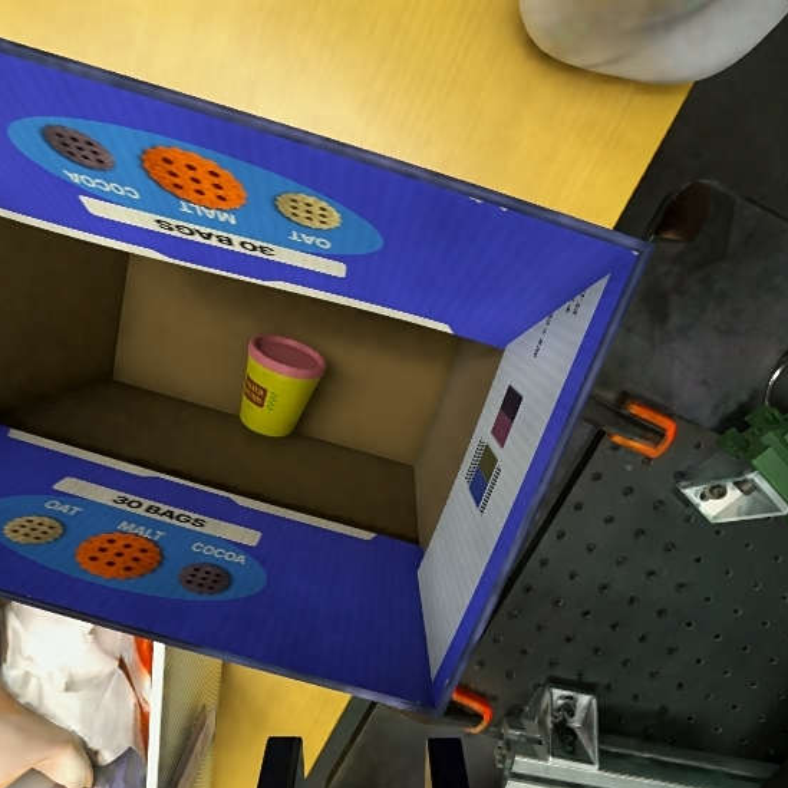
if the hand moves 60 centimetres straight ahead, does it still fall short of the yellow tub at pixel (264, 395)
No

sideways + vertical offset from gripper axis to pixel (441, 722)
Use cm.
Right by 5.2 centimetres and down by 24.9 centimetres

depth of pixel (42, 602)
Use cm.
16.8 centimetres

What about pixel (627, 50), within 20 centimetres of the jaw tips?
No

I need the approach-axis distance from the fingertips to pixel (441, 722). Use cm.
23.8 centimetres

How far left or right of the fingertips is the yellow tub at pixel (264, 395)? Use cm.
Left by 6.9 centimetres

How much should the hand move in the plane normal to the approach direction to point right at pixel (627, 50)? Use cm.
Right by 13.4 centimetres and up by 20.1 centimetres

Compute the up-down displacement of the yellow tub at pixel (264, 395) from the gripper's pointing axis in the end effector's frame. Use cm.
Up by 1.3 centimetres

